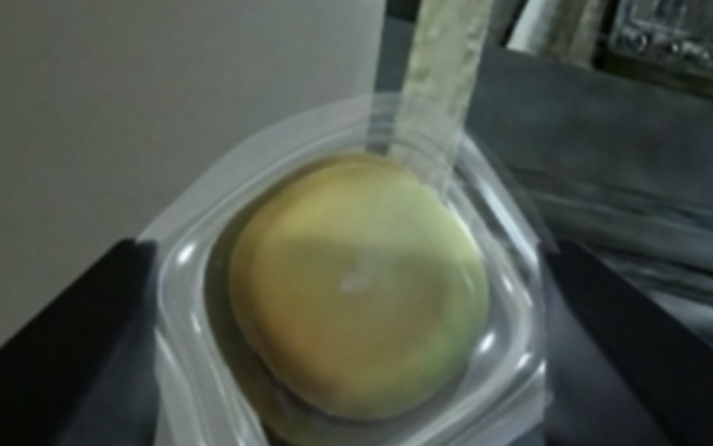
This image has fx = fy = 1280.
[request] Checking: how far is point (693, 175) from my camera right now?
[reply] 1399 millimetres.
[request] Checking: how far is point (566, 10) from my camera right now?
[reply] 1912 millimetres.
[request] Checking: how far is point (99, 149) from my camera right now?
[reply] 301 millimetres.
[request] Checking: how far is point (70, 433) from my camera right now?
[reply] 93 millimetres.
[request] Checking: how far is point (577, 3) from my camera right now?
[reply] 1934 millimetres.
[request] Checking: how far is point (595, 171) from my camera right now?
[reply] 1376 millimetres.
